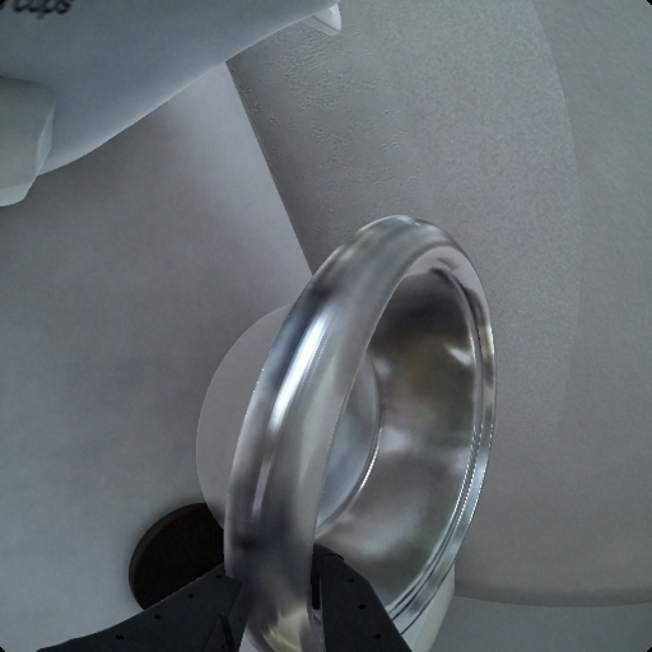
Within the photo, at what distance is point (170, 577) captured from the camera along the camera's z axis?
0.510 feet

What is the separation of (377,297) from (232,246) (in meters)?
0.194

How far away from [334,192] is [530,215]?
0.166 meters

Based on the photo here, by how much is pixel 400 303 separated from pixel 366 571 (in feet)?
0.568

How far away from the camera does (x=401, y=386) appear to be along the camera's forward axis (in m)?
0.243

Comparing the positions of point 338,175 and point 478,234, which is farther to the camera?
point 338,175

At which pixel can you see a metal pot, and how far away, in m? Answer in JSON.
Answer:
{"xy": [344, 455], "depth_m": 0.219}

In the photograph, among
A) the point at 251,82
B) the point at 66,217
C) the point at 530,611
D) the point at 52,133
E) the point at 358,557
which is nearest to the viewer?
the point at 52,133

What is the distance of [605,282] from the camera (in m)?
0.186

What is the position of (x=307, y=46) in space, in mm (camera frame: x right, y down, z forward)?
(-15, -226, 184)

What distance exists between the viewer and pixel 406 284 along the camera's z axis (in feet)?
0.525

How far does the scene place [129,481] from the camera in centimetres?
15.9

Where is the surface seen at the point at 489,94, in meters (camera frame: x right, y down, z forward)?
(0.113, -0.160, 0.155)

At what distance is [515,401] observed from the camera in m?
0.305

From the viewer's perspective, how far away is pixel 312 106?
0.218m

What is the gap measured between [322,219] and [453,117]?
0.492ft

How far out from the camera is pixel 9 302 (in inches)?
4.13

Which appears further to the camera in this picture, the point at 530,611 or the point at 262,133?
the point at 530,611
